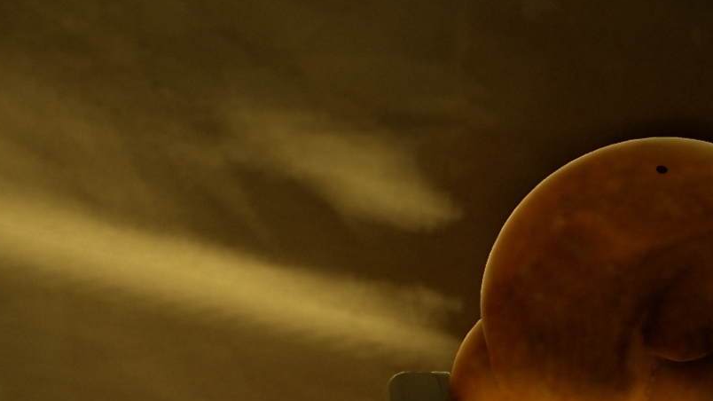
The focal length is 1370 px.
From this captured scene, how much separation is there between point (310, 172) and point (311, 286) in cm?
3.2

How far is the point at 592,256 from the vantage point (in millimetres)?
132

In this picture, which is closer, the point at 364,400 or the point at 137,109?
the point at 137,109

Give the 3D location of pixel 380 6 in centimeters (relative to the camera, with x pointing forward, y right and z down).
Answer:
(12.7, 0.2, -1.8)

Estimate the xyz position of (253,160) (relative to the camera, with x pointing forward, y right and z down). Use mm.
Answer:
(153, -12, -5)

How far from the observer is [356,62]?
13.5 centimetres

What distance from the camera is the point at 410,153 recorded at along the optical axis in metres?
0.15

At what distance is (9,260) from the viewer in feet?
0.58

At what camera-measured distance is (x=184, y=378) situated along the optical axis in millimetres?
216

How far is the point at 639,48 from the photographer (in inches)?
5.20

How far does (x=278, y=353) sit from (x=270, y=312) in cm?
1.6

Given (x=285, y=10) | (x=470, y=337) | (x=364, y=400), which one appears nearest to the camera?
(x=285, y=10)

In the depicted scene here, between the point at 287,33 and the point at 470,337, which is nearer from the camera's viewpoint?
the point at 287,33

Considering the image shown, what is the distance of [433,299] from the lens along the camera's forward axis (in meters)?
0.19

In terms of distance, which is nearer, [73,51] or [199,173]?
[73,51]

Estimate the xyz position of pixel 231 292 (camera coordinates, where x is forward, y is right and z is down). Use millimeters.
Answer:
(185, -17, 12)

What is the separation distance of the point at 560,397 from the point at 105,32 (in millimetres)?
58

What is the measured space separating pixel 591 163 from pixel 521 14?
0.02 metres

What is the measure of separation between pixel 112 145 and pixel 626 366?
0.197 ft

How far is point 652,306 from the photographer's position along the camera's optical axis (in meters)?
0.14

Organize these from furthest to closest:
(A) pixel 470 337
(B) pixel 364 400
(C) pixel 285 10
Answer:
(B) pixel 364 400, (A) pixel 470 337, (C) pixel 285 10

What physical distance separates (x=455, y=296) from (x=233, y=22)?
6.8cm

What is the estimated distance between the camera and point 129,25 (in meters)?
0.13
